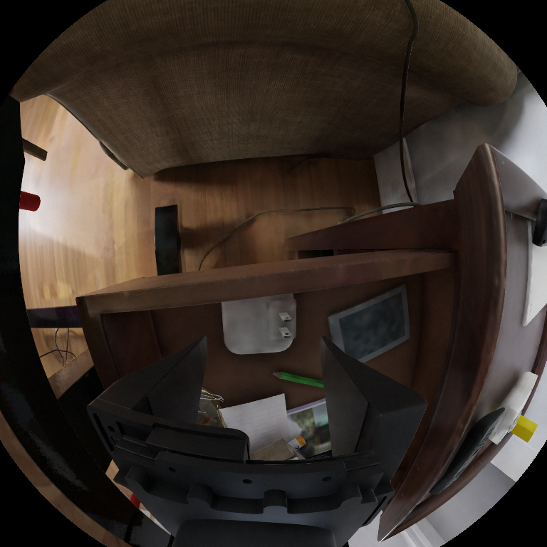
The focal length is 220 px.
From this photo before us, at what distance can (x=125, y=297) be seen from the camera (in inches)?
4.12

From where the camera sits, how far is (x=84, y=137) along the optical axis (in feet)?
1.840

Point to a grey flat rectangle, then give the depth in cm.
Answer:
(356, 334), 21.1 cm

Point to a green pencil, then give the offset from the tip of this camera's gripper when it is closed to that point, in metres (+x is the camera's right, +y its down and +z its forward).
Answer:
[313, 383], offset (0.048, 0.069, 0.074)

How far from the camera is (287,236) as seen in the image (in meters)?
0.753

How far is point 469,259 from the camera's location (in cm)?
10.9

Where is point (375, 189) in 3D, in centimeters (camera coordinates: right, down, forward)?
(42.1, -34.8, 79.7)

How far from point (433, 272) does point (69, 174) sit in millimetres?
1167

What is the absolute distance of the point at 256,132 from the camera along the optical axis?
48.1cm

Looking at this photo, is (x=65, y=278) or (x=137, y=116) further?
(x=65, y=278)

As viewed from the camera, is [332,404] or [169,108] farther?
[169,108]

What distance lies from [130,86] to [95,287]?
70.6 cm

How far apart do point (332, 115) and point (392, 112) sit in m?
0.154

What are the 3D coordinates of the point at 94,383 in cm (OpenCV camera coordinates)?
(-18.7, 11.5, 15.6)

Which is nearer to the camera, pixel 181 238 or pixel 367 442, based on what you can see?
pixel 367 442

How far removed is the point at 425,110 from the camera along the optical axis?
0.336 meters

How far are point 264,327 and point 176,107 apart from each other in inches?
17.57

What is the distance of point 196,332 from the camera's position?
0.190 metres

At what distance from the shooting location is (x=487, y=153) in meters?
0.069
